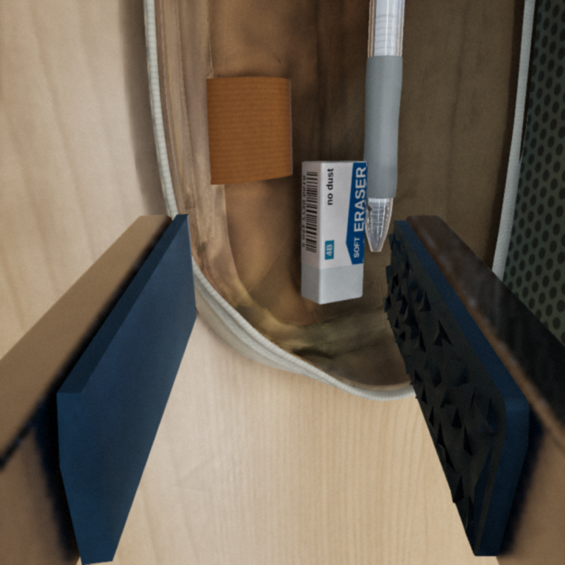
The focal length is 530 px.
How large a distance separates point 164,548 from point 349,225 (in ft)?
0.380

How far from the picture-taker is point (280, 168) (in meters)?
0.149

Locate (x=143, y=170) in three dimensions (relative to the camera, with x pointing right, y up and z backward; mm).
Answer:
(-36, 29, -139)

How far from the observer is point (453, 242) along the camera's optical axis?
7.9 cm

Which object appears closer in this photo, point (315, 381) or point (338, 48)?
point (338, 48)

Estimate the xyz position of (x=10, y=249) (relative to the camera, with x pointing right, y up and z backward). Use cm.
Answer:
(-6.5, 0.8, -12.7)

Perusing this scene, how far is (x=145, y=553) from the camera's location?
0.164 m

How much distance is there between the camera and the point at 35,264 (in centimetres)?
13.1

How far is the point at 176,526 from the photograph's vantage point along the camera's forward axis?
6.61 inches

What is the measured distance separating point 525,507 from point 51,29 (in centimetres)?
13.1

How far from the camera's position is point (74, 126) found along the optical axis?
0.128m

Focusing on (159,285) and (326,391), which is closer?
(159,285)

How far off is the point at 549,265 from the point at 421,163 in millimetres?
57

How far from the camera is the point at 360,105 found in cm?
16.3

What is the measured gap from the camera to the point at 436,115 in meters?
0.181

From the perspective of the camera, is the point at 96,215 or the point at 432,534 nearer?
the point at 96,215

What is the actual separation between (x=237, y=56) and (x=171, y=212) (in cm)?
4.7
